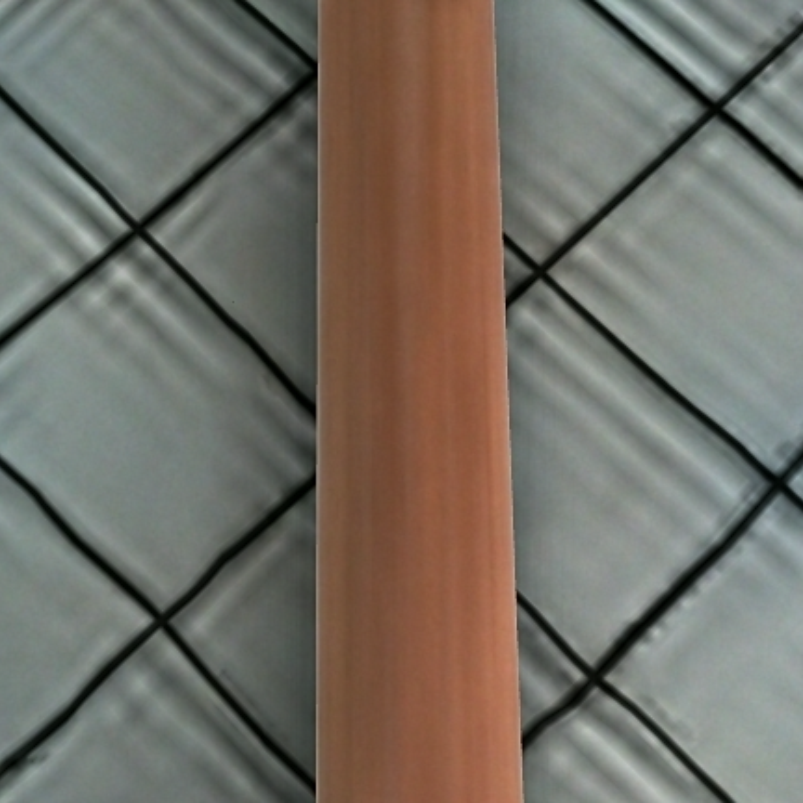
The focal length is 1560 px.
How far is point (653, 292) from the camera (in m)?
0.232
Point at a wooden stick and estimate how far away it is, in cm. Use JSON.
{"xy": [393, 625], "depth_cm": 19.0}
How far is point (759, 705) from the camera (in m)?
0.213
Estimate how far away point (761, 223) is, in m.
0.235
